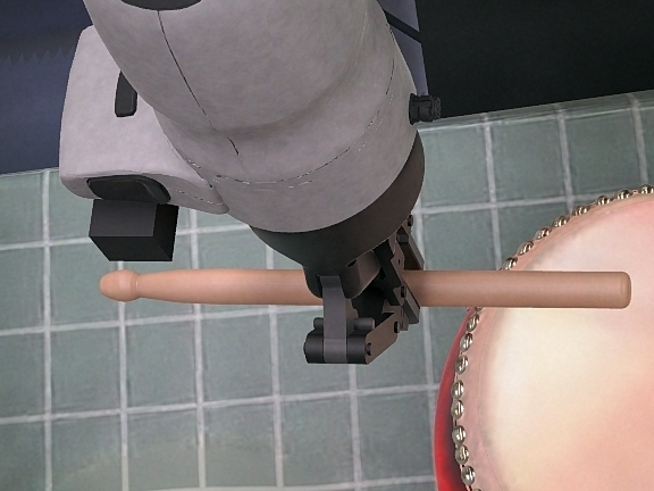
Prompt: Who's closer to the camera, the point at <126, 458> or the wooden drumstick near <523, 294>? Answer in a sentence.
Response: Between the wooden drumstick near <523, 294> and the point at <126, 458>, the nearer to the camera turns out to be the wooden drumstick near <523, 294>.

Prompt: Who's closer to the camera, the point at <95, 412> or the point at <269, 173>? Answer in a sentence.
Response: Between the point at <269, 173> and the point at <95, 412>, the nearer to the camera turns out to be the point at <269, 173>.

Prompt: Who's closer to the camera, the point at <442, 239> or the point at <391, 132>? Answer in a sentence.
Response: Between the point at <391, 132> and the point at <442, 239>, the nearer to the camera turns out to be the point at <391, 132>.

